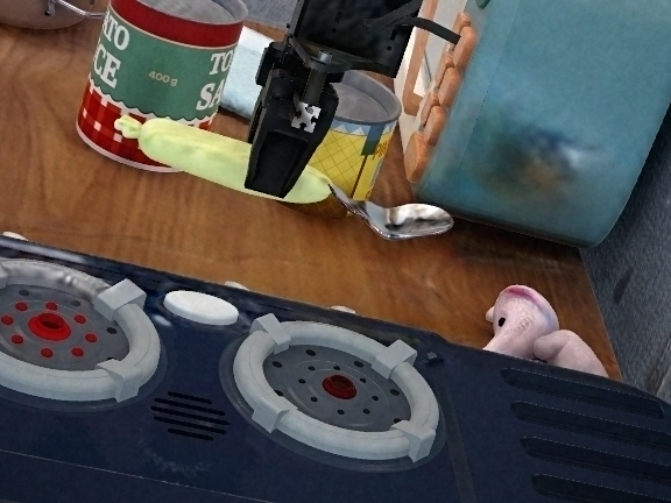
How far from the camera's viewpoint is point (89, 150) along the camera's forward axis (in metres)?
0.87

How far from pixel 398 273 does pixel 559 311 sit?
85mm

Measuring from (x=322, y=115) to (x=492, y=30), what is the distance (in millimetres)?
156

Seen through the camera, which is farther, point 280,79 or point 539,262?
point 539,262

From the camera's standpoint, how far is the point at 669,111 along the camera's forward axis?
0.93m

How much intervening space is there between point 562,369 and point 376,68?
0.15 metres

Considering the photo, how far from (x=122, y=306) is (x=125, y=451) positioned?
0.261 feet

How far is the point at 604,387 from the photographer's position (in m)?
0.74

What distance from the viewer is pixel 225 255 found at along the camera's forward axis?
32.58 inches

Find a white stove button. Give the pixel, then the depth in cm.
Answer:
[185,302], 69.5 cm

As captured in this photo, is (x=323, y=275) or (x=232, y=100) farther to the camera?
(x=232, y=100)

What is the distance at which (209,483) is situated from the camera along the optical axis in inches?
23.90

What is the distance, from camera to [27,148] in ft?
2.81

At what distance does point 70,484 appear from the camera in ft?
1.90

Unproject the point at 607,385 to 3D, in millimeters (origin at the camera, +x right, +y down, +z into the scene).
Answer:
(114, 57, 745)

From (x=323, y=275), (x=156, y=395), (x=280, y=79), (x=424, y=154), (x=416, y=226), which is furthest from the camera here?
(x=424, y=154)

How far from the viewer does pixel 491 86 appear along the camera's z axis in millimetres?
862

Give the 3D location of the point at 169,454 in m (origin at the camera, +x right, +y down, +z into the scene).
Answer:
(-0.057, 0.070, 0.614)
